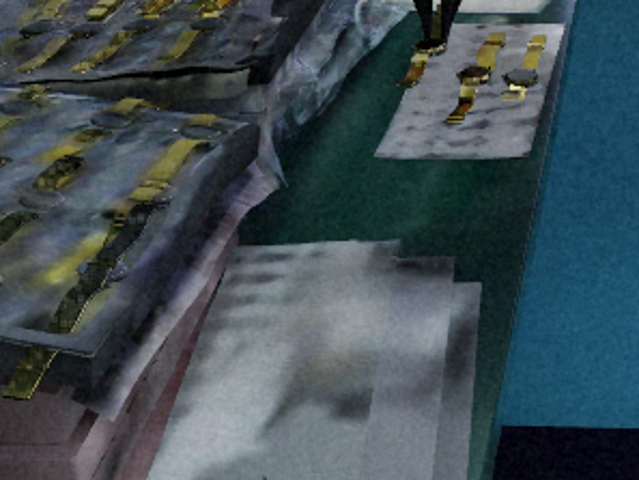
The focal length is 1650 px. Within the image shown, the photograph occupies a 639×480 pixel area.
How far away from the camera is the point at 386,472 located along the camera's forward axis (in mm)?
1208

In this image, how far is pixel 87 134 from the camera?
150.5 centimetres

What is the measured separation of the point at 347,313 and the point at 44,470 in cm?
36.8

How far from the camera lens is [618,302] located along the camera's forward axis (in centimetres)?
296.0

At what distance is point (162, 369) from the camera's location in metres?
1.35

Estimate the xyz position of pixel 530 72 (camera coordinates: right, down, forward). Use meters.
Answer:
(0.236, -0.189, 1.881)

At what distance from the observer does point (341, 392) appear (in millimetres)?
1313

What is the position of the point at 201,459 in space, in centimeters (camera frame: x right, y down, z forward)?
(-8.9, 16.6, 124.4)

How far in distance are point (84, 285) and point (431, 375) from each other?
0.29 metres

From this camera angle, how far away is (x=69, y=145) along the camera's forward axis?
148.2 cm

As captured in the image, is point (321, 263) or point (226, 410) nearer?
point (226, 410)

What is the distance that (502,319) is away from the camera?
1.40m

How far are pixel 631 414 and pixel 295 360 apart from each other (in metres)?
1.37

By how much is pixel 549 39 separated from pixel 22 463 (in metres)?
1.06

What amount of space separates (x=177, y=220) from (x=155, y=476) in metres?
0.22

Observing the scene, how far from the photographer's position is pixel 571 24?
81.46 inches

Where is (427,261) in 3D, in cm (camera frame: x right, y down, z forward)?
(9.7, 2.0, 151.1)

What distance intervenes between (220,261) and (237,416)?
0.856 ft

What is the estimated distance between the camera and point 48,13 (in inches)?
74.51
